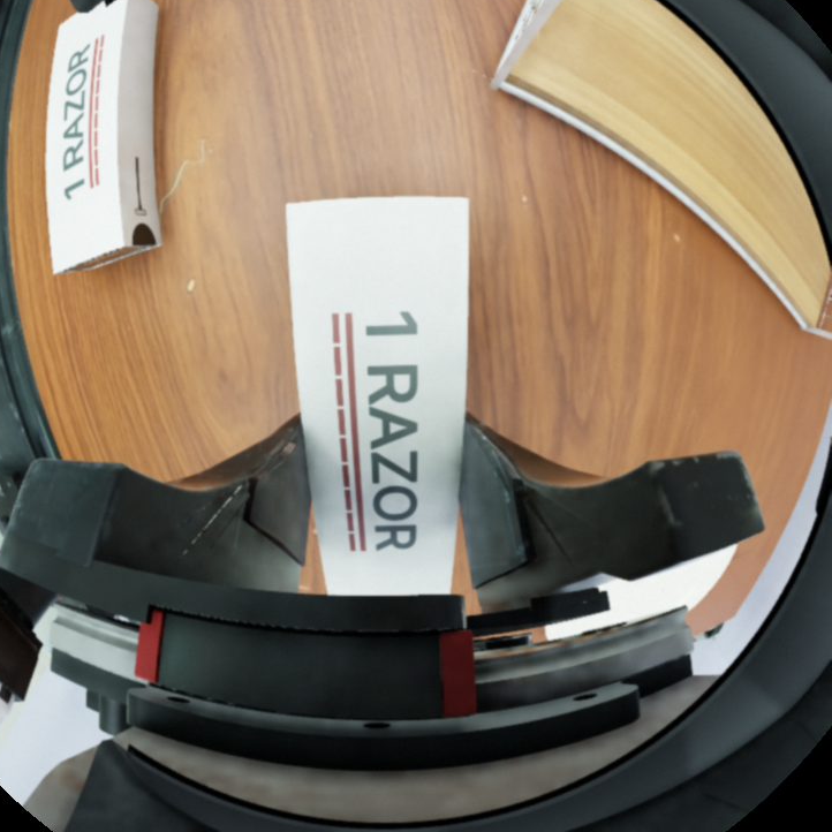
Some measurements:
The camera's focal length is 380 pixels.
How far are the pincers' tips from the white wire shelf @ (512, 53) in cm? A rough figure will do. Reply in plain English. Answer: Distance is 16cm.
